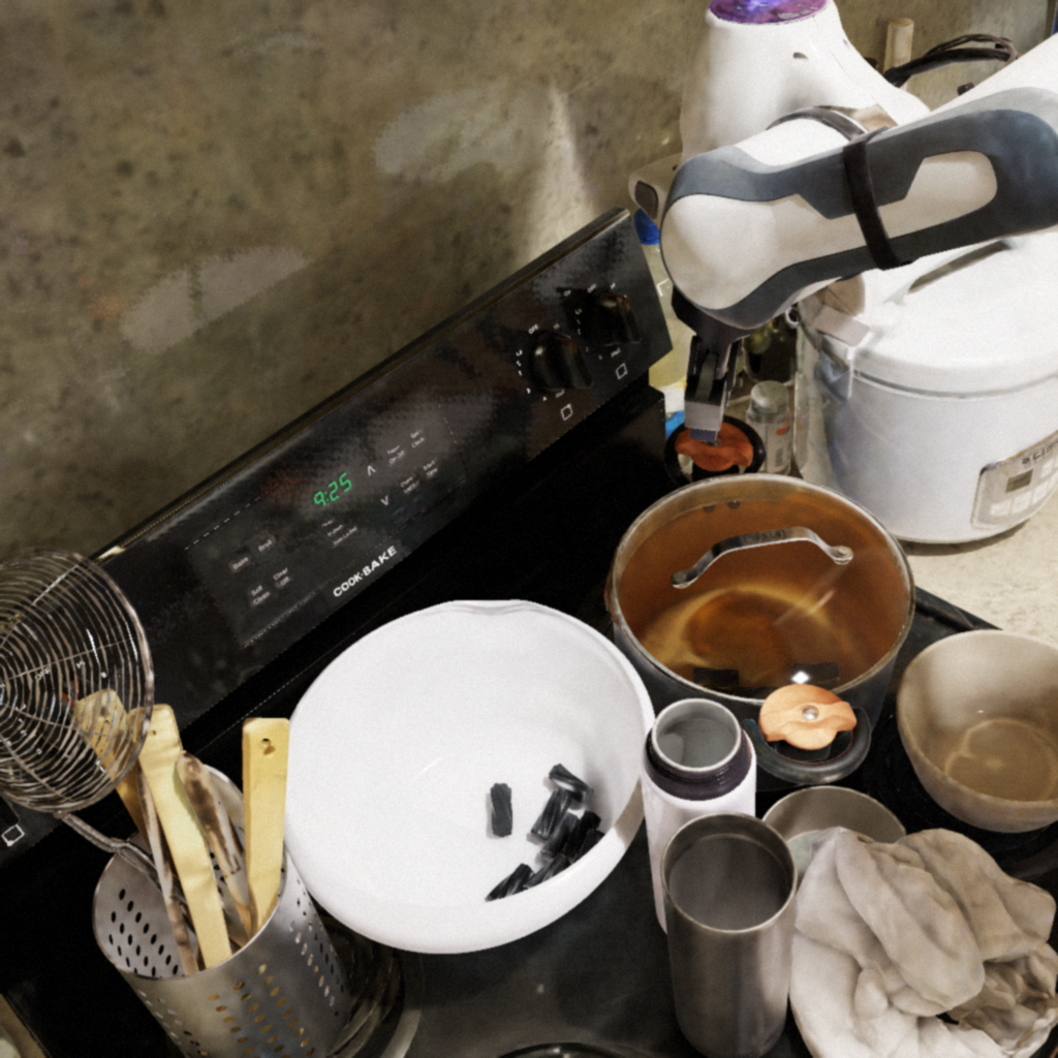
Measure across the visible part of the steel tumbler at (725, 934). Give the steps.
Physical size ~ 7.4 cm
Edge pixels: (667, 934), (792, 934)
Size in the image = 792 - 667 = 125 px
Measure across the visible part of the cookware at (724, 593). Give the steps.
Physical size ~ 22.7 cm
Edge pixels: (614, 610), (910, 566)
Size in the image = sqrt((910 - 614)**2 + (610 - 566)**2) = 299 px
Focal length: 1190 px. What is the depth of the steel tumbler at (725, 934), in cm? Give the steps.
Distance from the camera = focal length * physical size / size in the image = 1190 * 7.4 / 125 = 70.4 cm
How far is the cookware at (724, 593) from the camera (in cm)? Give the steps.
Distance from the camera = focal length * physical size / size in the image = 1190 * 22.7 / 299 = 90.3 cm
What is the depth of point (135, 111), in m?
0.78
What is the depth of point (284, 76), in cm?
85.0
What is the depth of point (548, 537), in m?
1.13
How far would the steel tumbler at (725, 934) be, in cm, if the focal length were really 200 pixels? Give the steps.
Distance from the camera = focal length * physical size / size in the image = 200 * 7.4 / 125 = 11.8 cm
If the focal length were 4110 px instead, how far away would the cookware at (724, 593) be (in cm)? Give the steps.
Distance from the camera = focal length * physical size / size in the image = 4110 * 22.7 / 299 = 312.0 cm
